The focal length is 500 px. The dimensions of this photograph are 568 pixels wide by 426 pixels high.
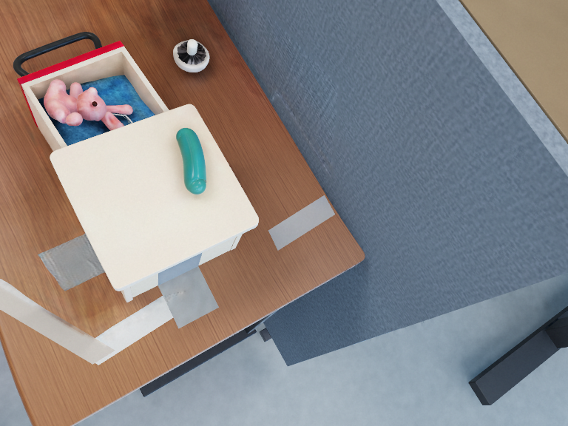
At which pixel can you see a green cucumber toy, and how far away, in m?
(189, 157), 0.473 m

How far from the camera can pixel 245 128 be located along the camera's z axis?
644mm

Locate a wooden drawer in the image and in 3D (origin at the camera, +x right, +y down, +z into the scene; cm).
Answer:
[85,70], at (-21.3, -15.3, 53.2)

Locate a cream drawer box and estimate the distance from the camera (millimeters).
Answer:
(137, 210), 465 millimeters

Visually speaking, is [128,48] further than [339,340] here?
No

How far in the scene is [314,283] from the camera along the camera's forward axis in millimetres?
589

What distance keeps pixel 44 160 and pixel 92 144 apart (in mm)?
124

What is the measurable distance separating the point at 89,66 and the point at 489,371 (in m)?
1.267

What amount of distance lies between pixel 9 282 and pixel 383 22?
1.464 feet

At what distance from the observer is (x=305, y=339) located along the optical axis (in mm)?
968

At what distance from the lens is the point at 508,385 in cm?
134.6

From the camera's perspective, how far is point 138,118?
0.552 meters

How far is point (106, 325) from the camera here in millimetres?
517

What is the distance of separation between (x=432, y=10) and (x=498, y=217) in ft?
0.571

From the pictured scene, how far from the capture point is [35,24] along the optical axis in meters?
0.626

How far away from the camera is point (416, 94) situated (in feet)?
1.424

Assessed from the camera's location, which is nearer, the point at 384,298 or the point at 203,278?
the point at 203,278

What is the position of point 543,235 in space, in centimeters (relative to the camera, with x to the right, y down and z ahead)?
(19.9, 1.7, 38.0)

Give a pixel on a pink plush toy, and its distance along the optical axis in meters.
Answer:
(63,106), 0.499 meters

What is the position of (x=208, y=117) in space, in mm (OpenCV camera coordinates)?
(-97, -123, 637)

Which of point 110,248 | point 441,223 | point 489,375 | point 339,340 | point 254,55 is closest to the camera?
point 110,248
